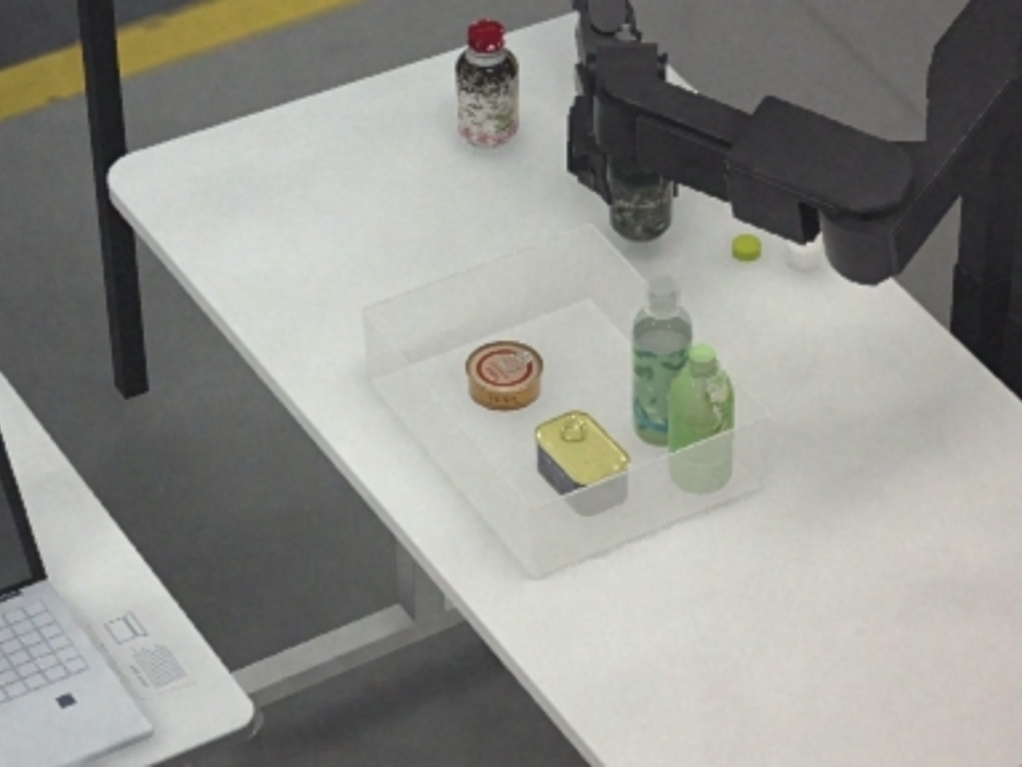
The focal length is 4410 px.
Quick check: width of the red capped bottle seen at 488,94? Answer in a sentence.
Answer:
It measures about 0.07 m.
